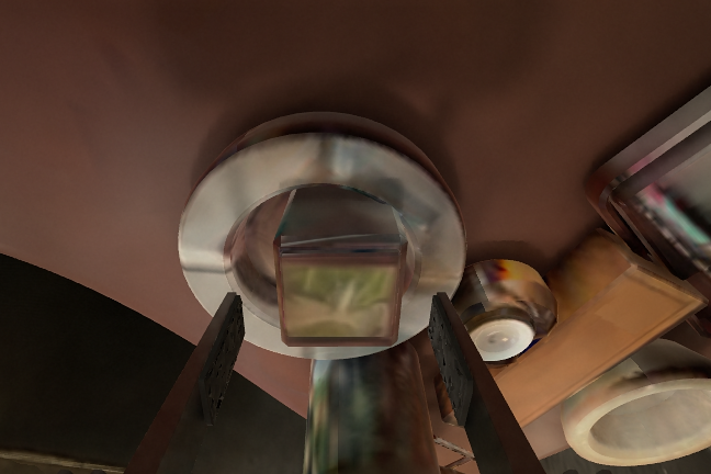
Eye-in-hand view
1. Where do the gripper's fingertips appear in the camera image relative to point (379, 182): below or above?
below
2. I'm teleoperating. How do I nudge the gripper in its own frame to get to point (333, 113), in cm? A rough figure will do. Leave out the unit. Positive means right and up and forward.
(0, 8, 5)
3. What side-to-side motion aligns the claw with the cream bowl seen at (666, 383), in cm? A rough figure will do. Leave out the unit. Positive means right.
20
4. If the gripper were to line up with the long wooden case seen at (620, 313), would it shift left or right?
right
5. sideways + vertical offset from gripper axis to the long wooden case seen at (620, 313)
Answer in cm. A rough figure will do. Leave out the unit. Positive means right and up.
(17, -3)
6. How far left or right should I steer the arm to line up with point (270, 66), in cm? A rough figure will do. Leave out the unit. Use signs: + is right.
-3
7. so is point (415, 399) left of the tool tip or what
nope
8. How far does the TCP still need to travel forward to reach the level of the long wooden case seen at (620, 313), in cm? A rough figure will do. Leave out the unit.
4
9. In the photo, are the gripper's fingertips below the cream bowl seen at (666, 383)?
nope
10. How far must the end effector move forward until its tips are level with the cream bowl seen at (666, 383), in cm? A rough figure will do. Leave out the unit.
3
